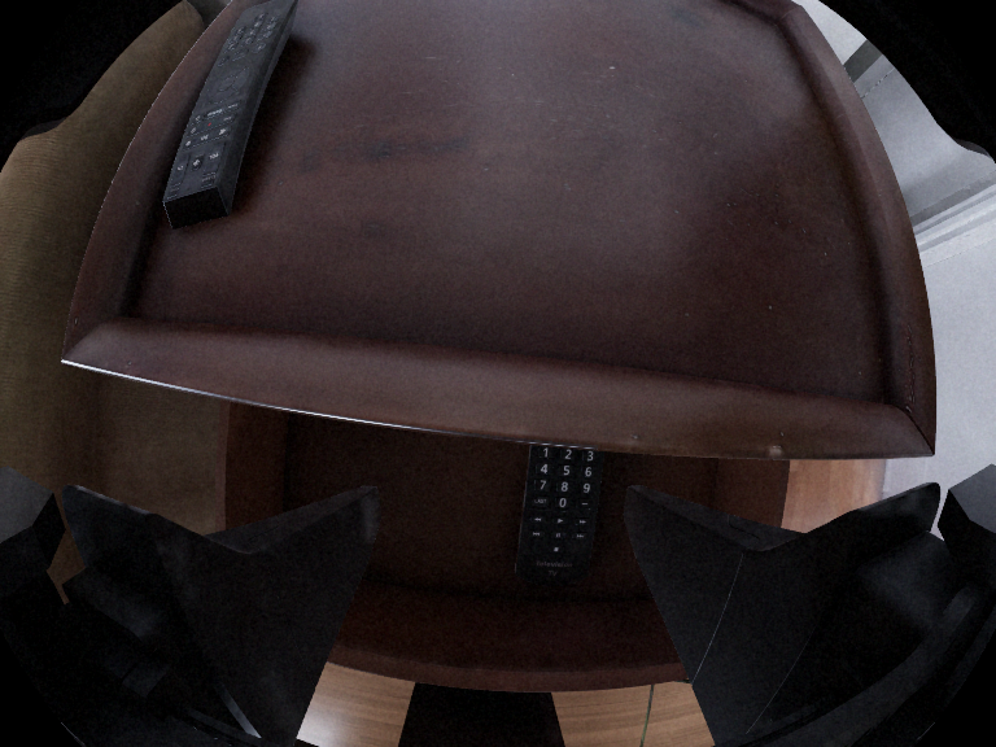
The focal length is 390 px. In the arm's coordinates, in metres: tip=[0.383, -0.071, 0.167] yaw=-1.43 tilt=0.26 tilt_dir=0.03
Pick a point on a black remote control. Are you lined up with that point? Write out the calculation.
Black remote control: pixel (559, 472)
Spot straight below the gripper: (493, 454)
Gap right in the picture: about 0.041 m
Gap up in the picture: about -0.010 m
Picture right, in the arm's axes = (cos(yaw), sin(yaw)) = (cos(-1.43), sin(-1.43)) = (0.140, -0.990)
Picture up, in the arm's axes = (-sin(yaw), cos(yaw)) = (0.990, 0.140)
Move = gap right * picture right + gap up * picture up = 0.041 * (0.140, -0.990) + (-0.010) * (0.990, 0.140) = (-0.004, -0.042) m
New position = tip + move = (0.383, -0.071) + (-0.004, -0.042) = (0.379, -0.113) m
Length of the move = sqrt((-0.004)^2 + (-0.042)^2) = 0.042 m
Lined up (within 0.02 m)? 0.042 >= 0.02, so no
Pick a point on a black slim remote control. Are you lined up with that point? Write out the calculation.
Black slim remote control: pixel (236, 103)
Spot straight below the gripper: (493, 454)
Gap right in the picture: about -0.141 m
Gap up in the picture: about 0.185 m
Picture right, in the arm's axes = (cos(yaw), sin(yaw)) = (cos(-1.43), sin(-1.43)) = (0.140, -0.990)
Picture up, in the arm's axes = (-sin(yaw), cos(yaw)) = (0.990, 0.140)
Move = gap right * picture right + gap up * picture up = -0.141 * (0.140, -0.990) + 0.185 * (0.990, 0.140) = (0.163, 0.165) m
New position = tip + move = (0.383, -0.071) + (0.163, 0.165) = (0.546, 0.094) m
Length of the move = sqrt(0.163^2 + 0.165^2) = 0.232 m
Lined up (within 0.02 m)? 0.232 >= 0.02, so no
